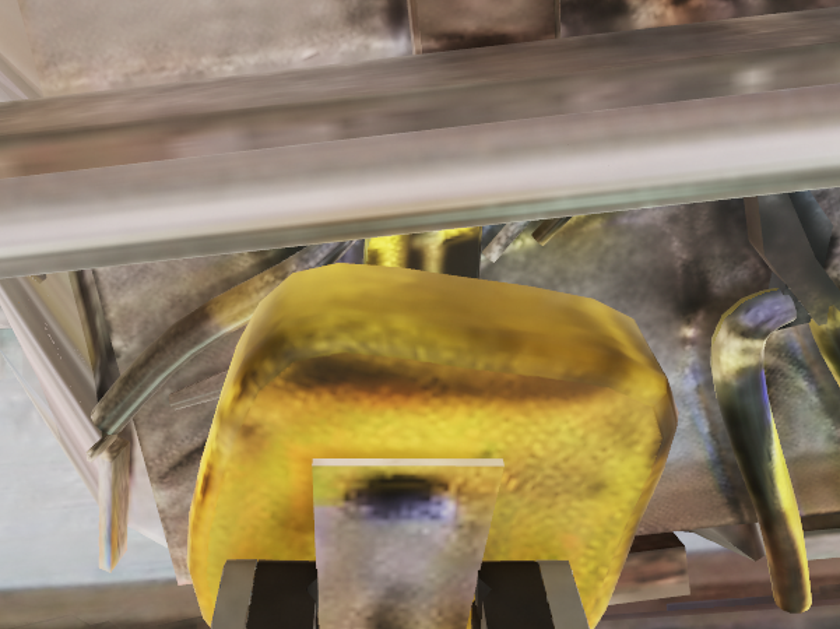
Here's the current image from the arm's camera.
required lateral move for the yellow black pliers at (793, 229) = right
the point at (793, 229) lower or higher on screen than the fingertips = higher
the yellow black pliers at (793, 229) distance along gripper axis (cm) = 15
